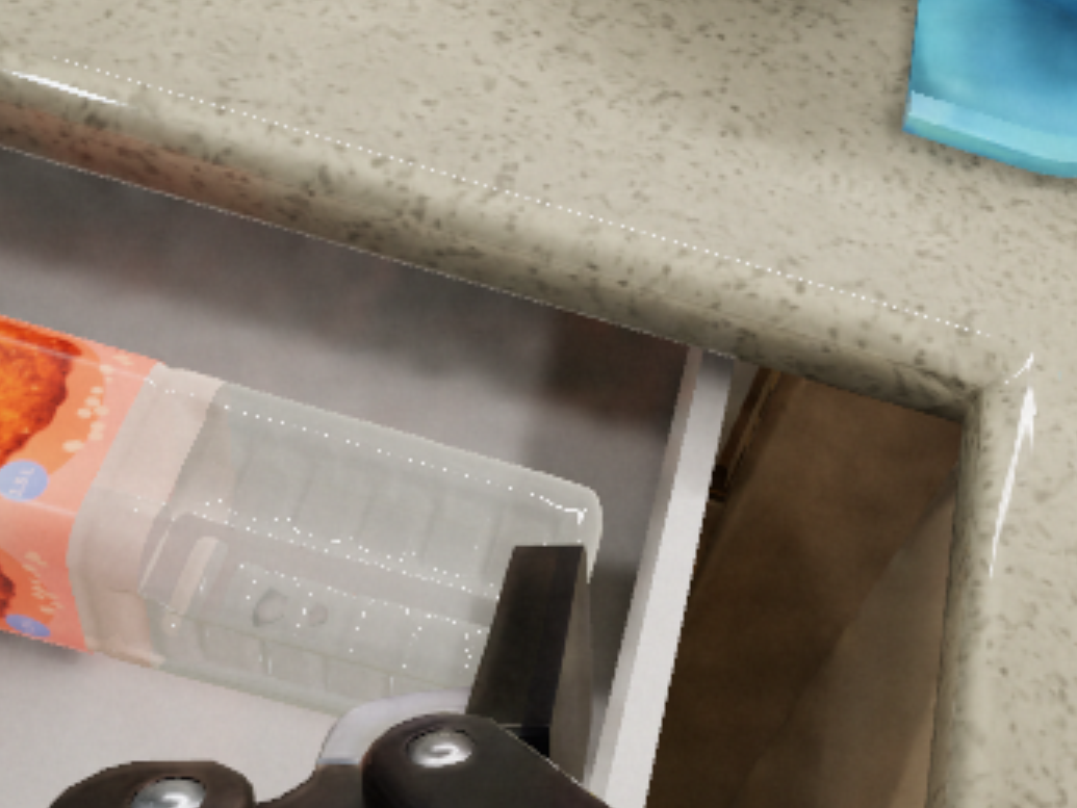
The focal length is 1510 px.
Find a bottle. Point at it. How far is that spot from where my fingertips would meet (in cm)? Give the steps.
Where the fingertips would meet: at (975, 586), depth ≈ 17.1 cm
Bottle: at (126, 541), depth ≈ 43.8 cm
Ahead = object depth − fingertip depth = 43.8 − 17.1 = 26.7 cm
Right of the fingertips ≈ -20.9 cm
Down from the fingertips ≈ 0.1 cm
Distance = √(ahead² + right² + down²) = √(26.7² + (-20.9)² + 0.1²) = 33.9 cm
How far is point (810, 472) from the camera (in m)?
0.616
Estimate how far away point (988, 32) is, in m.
0.584
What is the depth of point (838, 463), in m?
0.608
